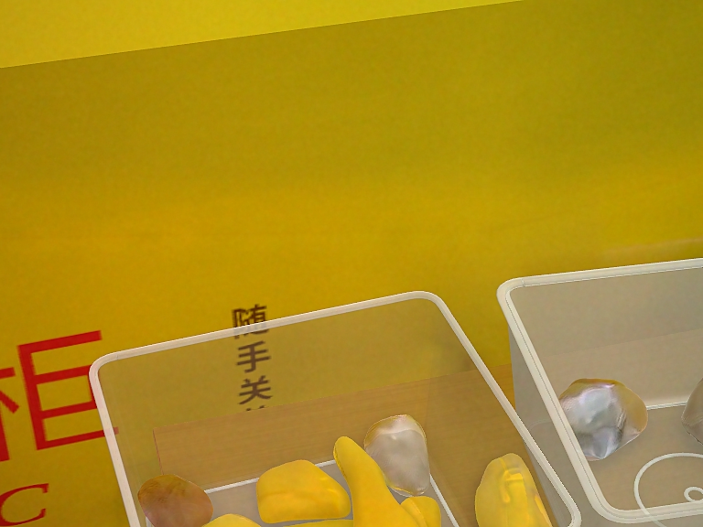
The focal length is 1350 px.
the spot at pixel (152,493) range from camera - 43.9 in
d(the spot at pixel (415,513), the spot at pixel (172,484)) - 8.0 in
the spot at pixel (415,513) z distance from camera - 43.3 in
